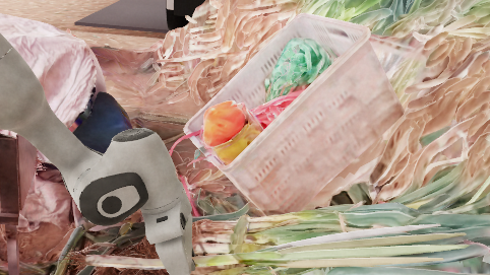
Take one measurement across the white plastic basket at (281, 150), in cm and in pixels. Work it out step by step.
True span: about 50.2 cm
Edges: (231, 181), (370, 43)
Apparent span = sqrt((370 - 231)^2 + (181 - 43)^2) = 196 px
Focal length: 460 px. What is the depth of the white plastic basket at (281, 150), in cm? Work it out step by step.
Depth = focal length * true span / apparent span = 460 * 50.2 / 196 = 117.8 cm
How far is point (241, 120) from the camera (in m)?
1.22
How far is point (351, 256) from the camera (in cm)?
93.4
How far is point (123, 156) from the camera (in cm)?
75.0
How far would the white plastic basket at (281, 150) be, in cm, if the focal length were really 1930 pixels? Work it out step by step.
Depth = focal length * true span / apparent span = 1930 * 50.2 / 196 = 494.3 cm
